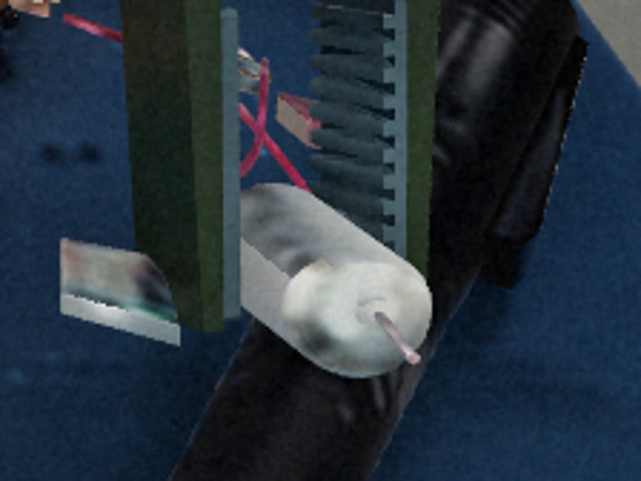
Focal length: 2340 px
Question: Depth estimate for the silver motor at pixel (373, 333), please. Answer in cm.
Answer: Roughly 33.7 centimeters.

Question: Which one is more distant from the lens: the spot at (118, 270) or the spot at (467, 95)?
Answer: the spot at (467, 95)

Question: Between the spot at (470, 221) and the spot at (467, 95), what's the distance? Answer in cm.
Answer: I'd say 3.0 centimeters.

